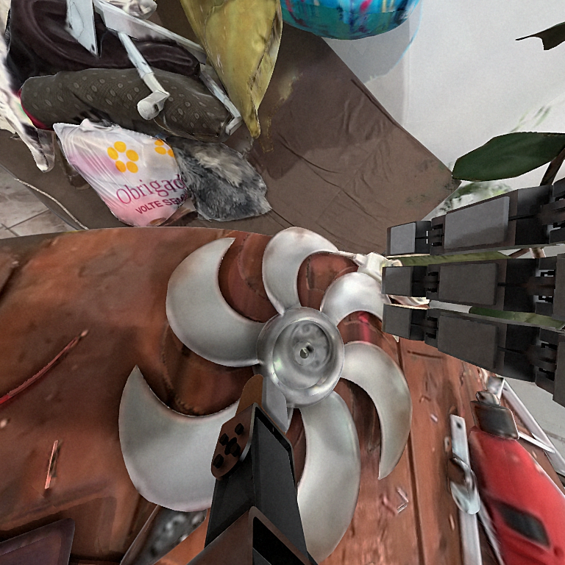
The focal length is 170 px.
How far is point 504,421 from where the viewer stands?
20.8cm

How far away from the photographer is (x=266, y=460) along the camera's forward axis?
0.071 meters

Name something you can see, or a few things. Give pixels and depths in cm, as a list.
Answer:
- rolled dotted quilt [92,100]: 40.0 cm
- silver fan blade [311,359]: 17.2 cm
- grey furry cloth [205,182]: 56.6 cm
- yellow bedding [227,30]: 38.0 cm
- white bracket [498,385]: 28.3 cm
- dark blanket [35,32]: 34.7 cm

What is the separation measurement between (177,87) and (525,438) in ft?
3.183

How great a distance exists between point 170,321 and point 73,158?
23.49 inches

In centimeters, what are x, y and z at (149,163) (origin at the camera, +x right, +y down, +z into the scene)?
(-35.2, -31.5, 46.3)

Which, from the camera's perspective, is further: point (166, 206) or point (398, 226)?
point (166, 206)

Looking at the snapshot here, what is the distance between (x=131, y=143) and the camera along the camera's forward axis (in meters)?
0.437

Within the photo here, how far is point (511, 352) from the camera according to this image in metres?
0.101

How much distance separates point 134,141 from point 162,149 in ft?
0.194

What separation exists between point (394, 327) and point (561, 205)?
118mm

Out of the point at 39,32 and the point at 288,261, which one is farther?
the point at 39,32

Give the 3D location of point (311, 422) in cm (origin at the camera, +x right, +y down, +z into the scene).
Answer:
(2.8, 13.4, 16.7)

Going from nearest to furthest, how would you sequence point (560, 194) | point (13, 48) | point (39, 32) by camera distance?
1. point (560, 194)
2. point (39, 32)
3. point (13, 48)

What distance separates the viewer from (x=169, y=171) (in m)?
0.514

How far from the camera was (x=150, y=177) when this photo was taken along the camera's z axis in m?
0.472

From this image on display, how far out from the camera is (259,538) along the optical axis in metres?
0.049

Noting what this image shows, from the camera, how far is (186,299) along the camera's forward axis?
0.154 meters
